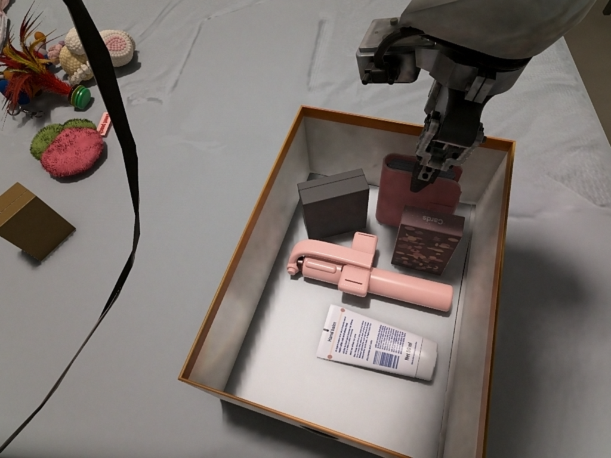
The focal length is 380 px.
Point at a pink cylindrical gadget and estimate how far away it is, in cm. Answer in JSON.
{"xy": [427, 293], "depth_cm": 38.3}
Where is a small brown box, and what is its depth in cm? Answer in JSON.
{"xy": [19, 217], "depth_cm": 43.0}
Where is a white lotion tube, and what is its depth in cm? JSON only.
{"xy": [373, 344], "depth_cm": 37.1}
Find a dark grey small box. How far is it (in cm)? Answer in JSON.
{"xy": [329, 213], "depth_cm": 40.9}
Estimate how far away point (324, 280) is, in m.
0.412
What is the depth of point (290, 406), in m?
0.367
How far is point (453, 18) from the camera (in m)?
0.206
